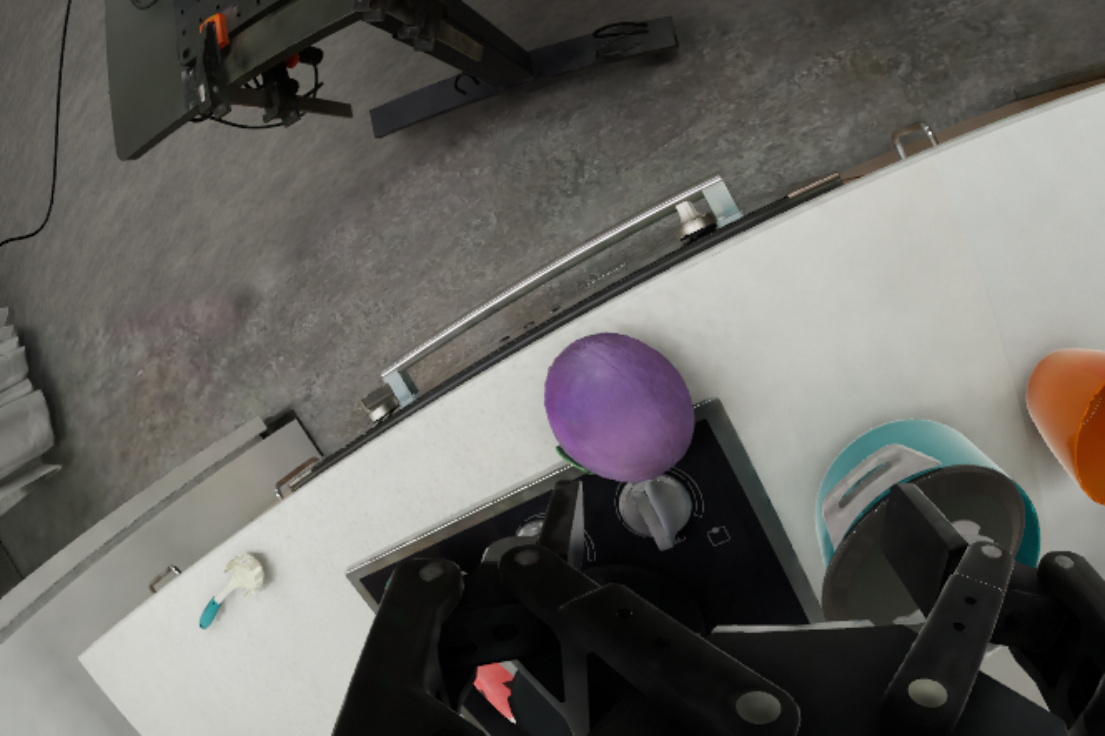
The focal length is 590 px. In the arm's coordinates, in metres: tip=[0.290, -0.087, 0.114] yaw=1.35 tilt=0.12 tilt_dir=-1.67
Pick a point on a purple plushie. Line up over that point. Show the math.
Purple plushie: pixel (613, 382)
Spot straight below the gripper: (722, 362)
Gap right in the picture ≈ -0.051 m
Gap up in the picture ≈ 0.002 m
Picture right, in the arm's axes = (cos(yaw), sin(yaw)) = (cos(1.35), sin(1.35)) = (0.219, 0.976)
Picture up, in the arm's axes = (-sin(yaw), cos(yaw)) = (-0.976, 0.219)
Move = gap right × picture right + gap up × picture up = -0.051 × (0.219, 0.976) + 0.002 × (-0.976, 0.219) = (-0.013, -0.049) m
New position = tip + move = (0.290, -0.087) + (-0.013, -0.049) = (0.277, -0.136) m
Distance to move = √((-0.013)² + (-0.049)²) = 0.051 m
Lined up before moving (within 0.02 m)? 0.051 ≥ 0.02, so no
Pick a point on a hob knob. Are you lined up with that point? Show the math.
Hob knob: pixel (656, 497)
Spot straight below the gripper: (722, 362)
Gap right in the picture ≈ -0.033 m
Gap up in the picture ≈ -0.076 m
Picture right, in the arm's axes = (cos(yaw), sin(yaw)) = (cos(1.35), sin(1.35)) = (0.219, 0.976)
Picture up, in the arm's axes = (-sin(yaw), cos(yaw)) = (-0.976, 0.219)
Move = gap right × picture right + gap up × picture up = -0.033 × (0.219, 0.976) + (-0.076) × (-0.976, 0.219) = (0.067, -0.049) m
New position = tip + move = (0.290, -0.087) + (0.067, -0.049) = (0.357, -0.136) m
Distance to move = √(0.067² + (-0.049)²) = 0.083 m
Lined up (within 0.02 m)? 0.083 ≥ 0.02, so no
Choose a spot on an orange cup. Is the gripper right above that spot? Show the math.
Orange cup: pixel (1079, 390)
Spot straight below the gripper: (722, 362)
Gap right in the picture ≈ 0.175 m
Gap up in the picture ≈ 0.018 m (as if seen from straight overhead; perspective puts the point's pixel below the landing spot)
Picture right, in the arm's axes = (cos(yaw), sin(yaw)) = (cos(1.35), sin(1.35)) = (0.219, 0.976)
Picture up, in the arm's axes = (-sin(yaw), cos(yaw)) = (-0.976, 0.219)
Move = gap right × picture right + gap up × picture up = 0.175 × (0.219, 0.976) + 0.018 × (-0.976, 0.219) = (0.021, 0.175) m
New position = tip + move = (0.290, -0.087) + (0.021, 0.175) = (0.311, 0.088) m
Distance to move = √(0.021² + 0.175²) = 0.176 m
Lined up (within 0.02 m)? 0.176 ≥ 0.02, so no
